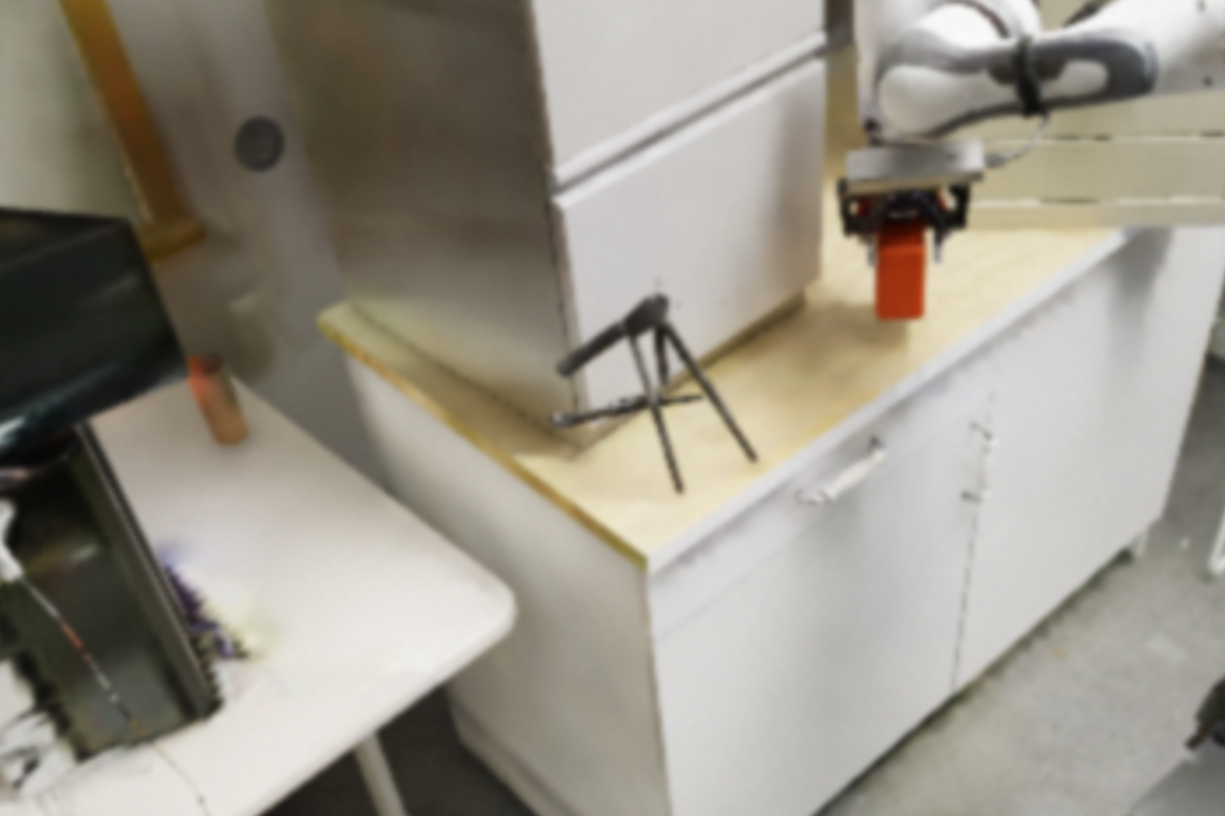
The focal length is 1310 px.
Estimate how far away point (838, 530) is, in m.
1.638
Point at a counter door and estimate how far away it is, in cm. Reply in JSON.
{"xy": [761, 698], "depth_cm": 172.5}
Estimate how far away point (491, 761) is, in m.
2.250
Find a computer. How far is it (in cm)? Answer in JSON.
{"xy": [50, 513], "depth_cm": 121.9}
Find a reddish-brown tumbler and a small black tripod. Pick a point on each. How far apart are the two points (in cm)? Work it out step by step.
Reddish-brown tumbler: pixel (211, 379), depth ≈ 172.8 cm
Small black tripod: pixel (656, 320), depth ≈ 125.3 cm
Difference in the image plane ≈ 58.8 cm
Depth difference = 172.8 - 125.3 = 47.5 cm
Straight-line distance = √(difference in the image plane² + depth difference²) = √(58.8² + 47.5²) = 75.6 cm
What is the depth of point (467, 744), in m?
2.310
